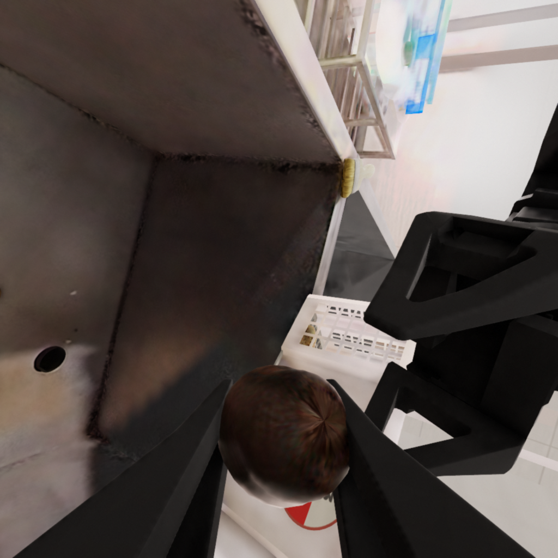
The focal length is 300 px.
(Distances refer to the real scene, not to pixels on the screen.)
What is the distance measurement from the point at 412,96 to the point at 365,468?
197.8cm

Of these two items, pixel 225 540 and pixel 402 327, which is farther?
pixel 225 540

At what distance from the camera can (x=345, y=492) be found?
83 mm

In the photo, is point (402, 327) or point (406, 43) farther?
point (406, 43)

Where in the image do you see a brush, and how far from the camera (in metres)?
(350,179), 0.438 metres

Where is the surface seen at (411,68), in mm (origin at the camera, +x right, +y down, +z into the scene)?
(658, -1044, 1501)

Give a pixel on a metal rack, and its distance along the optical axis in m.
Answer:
(333, 61), 1.454 m

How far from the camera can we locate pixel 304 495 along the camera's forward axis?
69 millimetres

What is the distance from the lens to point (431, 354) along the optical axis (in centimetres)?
18.7

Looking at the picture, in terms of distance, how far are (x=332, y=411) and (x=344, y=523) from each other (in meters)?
0.033

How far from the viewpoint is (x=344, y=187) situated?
436mm

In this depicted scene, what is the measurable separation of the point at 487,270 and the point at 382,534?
0.339ft

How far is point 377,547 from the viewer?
0.076m

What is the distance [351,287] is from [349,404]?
1406 millimetres

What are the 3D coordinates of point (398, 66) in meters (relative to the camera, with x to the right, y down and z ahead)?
(0.612, -1.091, 1.556)

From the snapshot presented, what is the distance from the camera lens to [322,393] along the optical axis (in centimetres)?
7.5

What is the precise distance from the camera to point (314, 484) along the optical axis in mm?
67

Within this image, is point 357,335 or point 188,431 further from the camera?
point 357,335

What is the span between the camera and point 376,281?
1.407 m
